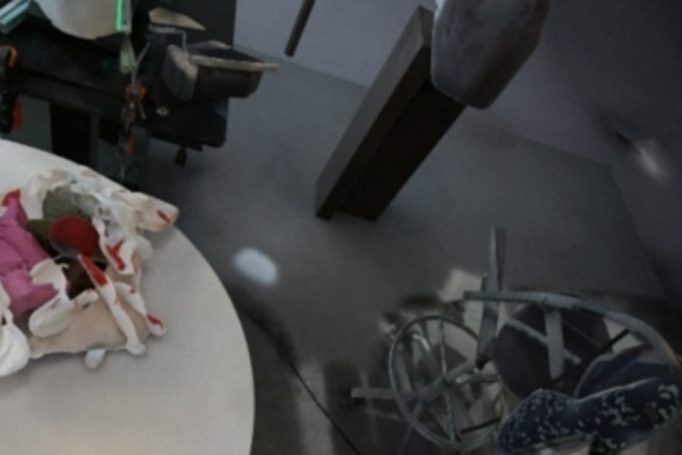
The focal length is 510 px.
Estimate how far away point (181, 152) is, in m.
2.024
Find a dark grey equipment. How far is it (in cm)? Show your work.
Location: (207, 63)
Opposite edges: (196, 95), (214, 41)
Size in the image = √((214 - 196)² + (95 - 41)²) = 57 px
Real size ≈ 12.3 cm
Distance from the camera = focal length · real size / size in the image = 510 · 12.3 / 57 = 110.1 cm
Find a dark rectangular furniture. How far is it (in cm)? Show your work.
Location: (356, 174)
Opposite edges: (359, 105), (434, 148)
Size in the image = √((434 - 359)² + (148 - 105)²) = 86 px
Real size ≈ 33.2 cm
Distance from the camera = focal length · real size / size in the image = 510 · 33.2 / 86 = 196.9 cm
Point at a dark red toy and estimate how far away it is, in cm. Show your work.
Location: (63, 235)
Opposite edges: (41, 218), (95, 253)
Size in the image = √((95 - 41)² + (253 - 218)²) = 64 px
Real size ≈ 10.5 cm
Distance from the camera = focal length · real size / size in the image = 510 · 10.5 / 64 = 83.7 cm
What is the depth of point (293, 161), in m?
2.367
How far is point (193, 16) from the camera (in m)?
1.265
